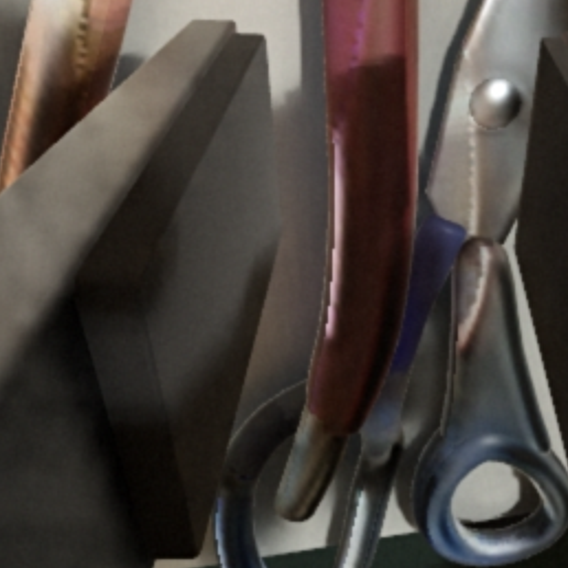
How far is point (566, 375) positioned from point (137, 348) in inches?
1.30

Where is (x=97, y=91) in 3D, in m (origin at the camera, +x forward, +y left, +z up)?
(0.113, 0.026, 0.029)

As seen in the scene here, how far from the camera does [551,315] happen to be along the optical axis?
2.31 inches

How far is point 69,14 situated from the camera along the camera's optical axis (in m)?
0.10

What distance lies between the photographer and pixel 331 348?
0.13m

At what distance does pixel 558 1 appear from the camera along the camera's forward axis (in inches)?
4.15

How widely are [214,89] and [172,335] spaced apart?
23mm

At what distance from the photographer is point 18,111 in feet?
0.38

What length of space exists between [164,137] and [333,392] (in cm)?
8.8

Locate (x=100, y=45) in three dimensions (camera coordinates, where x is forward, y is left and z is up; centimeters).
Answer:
(10.8, 2.5, 3.4)

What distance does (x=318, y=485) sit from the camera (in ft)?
0.47

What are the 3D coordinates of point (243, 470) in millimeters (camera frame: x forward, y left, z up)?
(152, 7, -38)

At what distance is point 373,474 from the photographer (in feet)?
0.50

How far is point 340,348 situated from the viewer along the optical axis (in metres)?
0.13

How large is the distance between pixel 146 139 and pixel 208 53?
0.02 metres

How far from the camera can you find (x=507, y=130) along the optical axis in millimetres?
117
